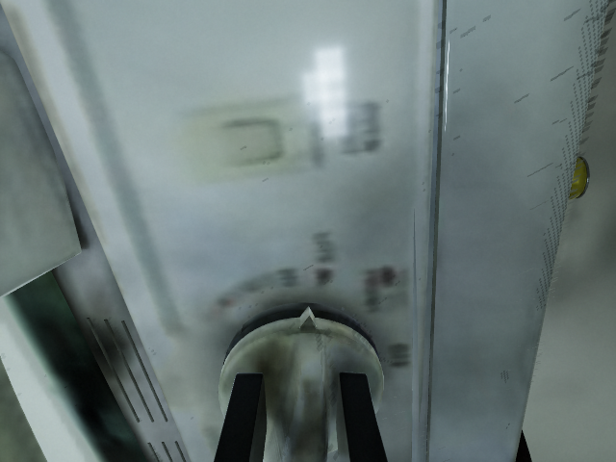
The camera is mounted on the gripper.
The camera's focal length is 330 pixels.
- How far is the spot at pixel column 176, row 384 from me, looking through this camera?
- 109 mm.
- Who is nearer to the camera, the spot at pixel column 468, row 114 or the spot at pixel column 473, row 376?
- The spot at pixel column 468, row 114.
- Please tell me the depth of the spot at pixel column 535, row 145 as seen from the camera.
- 78 mm.
- For this image, determine the depth of the spot at pixel column 329, row 321.
- 87 mm.
- Distance of the spot at pixel column 30, row 148 from the lens?
- 81 mm.
